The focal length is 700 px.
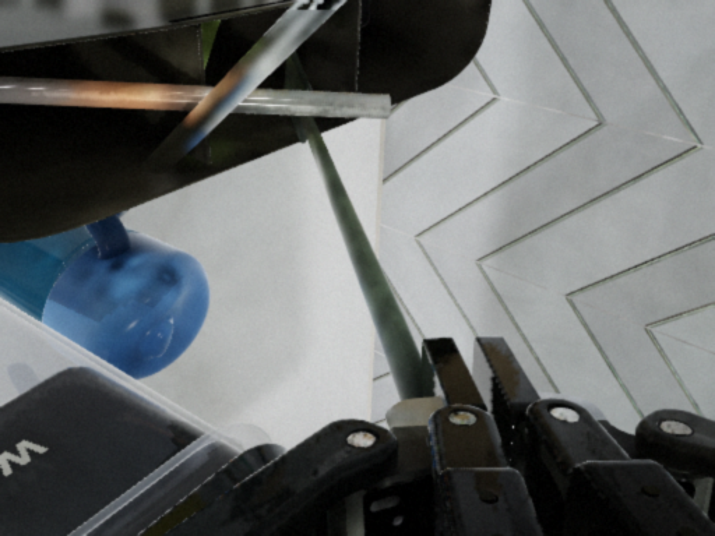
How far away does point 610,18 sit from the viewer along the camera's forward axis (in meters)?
0.466

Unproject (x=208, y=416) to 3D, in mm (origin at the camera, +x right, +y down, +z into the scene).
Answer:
(-121, 121, 569)

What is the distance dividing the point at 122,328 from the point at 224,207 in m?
0.244

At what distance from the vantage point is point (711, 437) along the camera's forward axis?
0.379ft

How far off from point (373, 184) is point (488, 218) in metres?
0.114

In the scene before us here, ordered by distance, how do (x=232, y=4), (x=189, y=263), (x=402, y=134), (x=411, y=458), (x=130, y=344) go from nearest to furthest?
(x=411, y=458), (x=232, y=4), (x=130, y=344), (x=189, y=263), (x=402, y=134)

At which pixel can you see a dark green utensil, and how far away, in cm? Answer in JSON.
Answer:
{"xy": [393, 321], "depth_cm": 18.5}

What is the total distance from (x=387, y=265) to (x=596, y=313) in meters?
0.209

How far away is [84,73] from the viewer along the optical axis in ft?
0.949

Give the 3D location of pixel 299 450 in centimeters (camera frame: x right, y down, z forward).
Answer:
(-0.9, 2.9, 11.3)

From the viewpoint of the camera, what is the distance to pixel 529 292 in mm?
592

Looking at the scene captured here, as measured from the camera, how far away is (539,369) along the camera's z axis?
0.617 metres

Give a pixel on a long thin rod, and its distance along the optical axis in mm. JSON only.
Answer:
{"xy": [236, 91], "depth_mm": 207}

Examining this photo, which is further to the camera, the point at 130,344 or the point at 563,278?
the point at 563,278

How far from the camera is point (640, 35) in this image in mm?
458

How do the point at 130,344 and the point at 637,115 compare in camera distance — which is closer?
the point at 130,344

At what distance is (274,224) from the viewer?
0.551 metres

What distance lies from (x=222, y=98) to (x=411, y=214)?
440mm

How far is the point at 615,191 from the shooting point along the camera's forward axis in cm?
51.0
